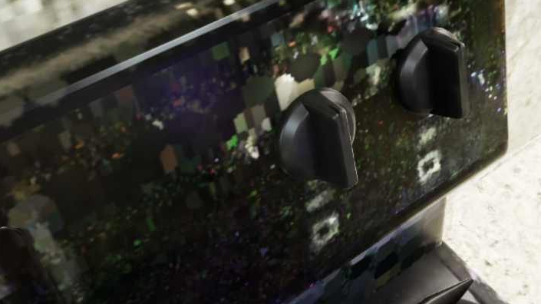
What's the z-distance of the spot at pixel [514, 257] from the camera?
58.1 centimeters
Quick one: the burner knob at [308, 126] or the spot at pixel [426, 205], which is farther out from the camera?
the spot at pixel [426, 205]
Q: distance between the burner knob at [308, 126] and the spot at pixel [479, 201]?
39.7 centimeters
Estimate the distance between the camera and the spot at pixel [347, 138].
28.1 centimeters
Which is nearer to us in this shot, the spot at pixel [479, 201] or the spot at pixel [180, 12]?
the spot at pixel [180, 12]
